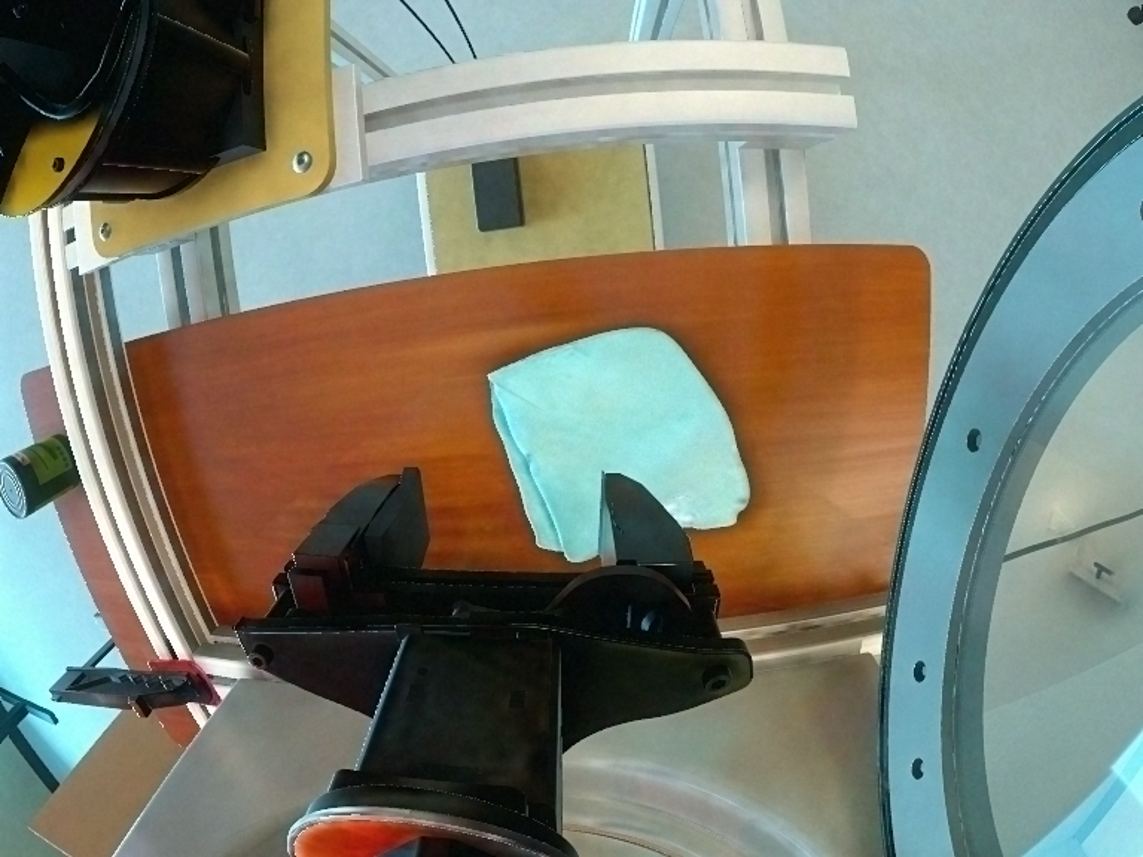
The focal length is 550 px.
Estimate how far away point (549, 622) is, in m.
0.09
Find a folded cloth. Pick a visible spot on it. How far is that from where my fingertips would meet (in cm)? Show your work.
Where the fingertips would meet: at (513, 509), depth ≈ 15.5 cm
Folded cloth: at (538, 411), depth ≈ 25.2 cm
Ahead = object depth - fingertip depth = 25.2 - 15.5 = 9.7 cm
Right of the fingertips ≈ 0.1 cm
Down from the fingertips ≈ -3.1 cm
Straight-line distance = sqrt(ahead^2 + right^2 + down^2) = sqrt(9.7^2 + 0.1^2 + (-3.1)^2) = 10.2 cm
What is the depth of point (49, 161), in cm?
9.8
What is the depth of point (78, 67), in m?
0.09
